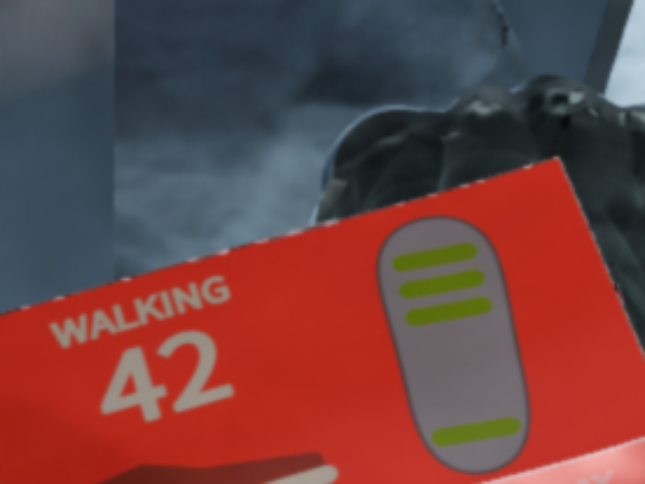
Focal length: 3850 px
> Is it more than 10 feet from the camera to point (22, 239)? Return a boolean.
false
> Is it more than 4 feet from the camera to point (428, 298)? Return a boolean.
true
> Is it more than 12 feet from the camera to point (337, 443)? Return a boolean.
false
